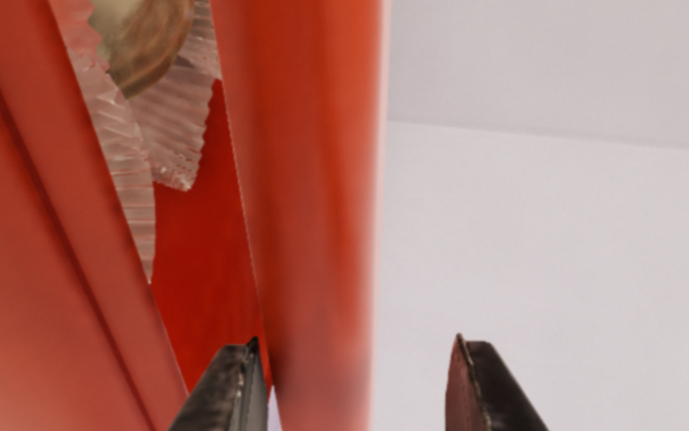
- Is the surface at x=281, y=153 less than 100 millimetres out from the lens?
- Yes.
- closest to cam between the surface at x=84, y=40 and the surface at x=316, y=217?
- The surface at x=316, y=217.
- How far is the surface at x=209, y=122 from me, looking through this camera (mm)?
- 252 millimetres.
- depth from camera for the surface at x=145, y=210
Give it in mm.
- 186 millimetres.
